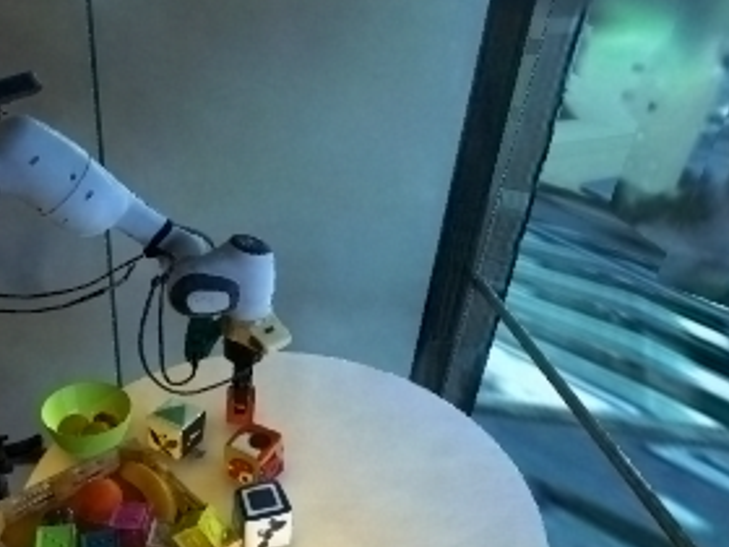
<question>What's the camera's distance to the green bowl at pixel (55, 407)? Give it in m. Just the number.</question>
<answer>1.28</answer>
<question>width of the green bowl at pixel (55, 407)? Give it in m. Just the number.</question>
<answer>0.16</answer>
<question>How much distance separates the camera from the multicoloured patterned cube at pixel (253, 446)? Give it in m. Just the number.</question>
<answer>1.23</answer>
